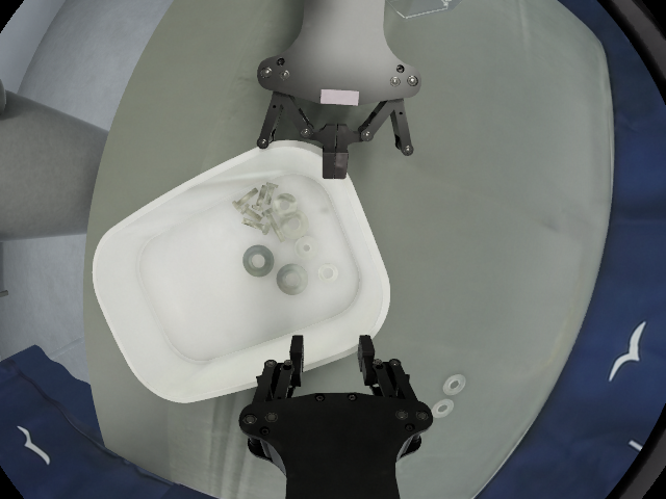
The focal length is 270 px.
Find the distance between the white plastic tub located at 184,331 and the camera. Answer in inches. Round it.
10 inches from the camera.
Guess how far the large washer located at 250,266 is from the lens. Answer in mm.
About 238 millimeters.
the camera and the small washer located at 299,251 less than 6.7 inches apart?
no
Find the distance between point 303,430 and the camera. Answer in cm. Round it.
I'd estimate 10 centimeters.
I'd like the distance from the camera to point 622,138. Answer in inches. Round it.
9 inches.
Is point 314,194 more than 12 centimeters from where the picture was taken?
yes
